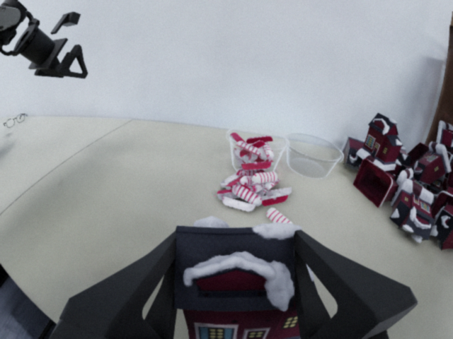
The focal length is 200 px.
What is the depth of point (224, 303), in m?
0.08
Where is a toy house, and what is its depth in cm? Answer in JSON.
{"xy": [427, 173], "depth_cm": 30.2}
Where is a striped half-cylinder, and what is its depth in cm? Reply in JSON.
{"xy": [250, 194], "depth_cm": 30.8}
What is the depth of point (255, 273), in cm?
8.3
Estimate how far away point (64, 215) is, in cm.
24.2
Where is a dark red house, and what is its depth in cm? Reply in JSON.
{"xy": [418, 210], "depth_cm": 23.5}
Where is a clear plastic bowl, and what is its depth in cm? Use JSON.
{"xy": [304, 148], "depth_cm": 48.2}
